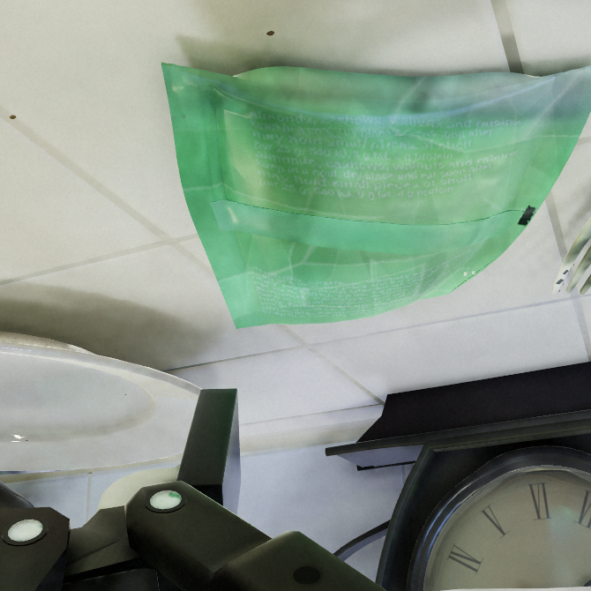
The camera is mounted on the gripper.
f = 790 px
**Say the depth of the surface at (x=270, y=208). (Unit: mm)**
179 millimeters

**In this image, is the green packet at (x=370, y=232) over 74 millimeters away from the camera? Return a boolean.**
True

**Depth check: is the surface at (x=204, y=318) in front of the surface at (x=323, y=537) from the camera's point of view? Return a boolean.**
True

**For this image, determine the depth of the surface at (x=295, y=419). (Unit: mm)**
461 millimeters

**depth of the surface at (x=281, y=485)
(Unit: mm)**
486 millimeters

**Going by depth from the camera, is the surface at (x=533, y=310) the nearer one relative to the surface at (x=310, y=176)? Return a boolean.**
False

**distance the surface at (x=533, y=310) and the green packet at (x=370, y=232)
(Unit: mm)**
152 millimeters

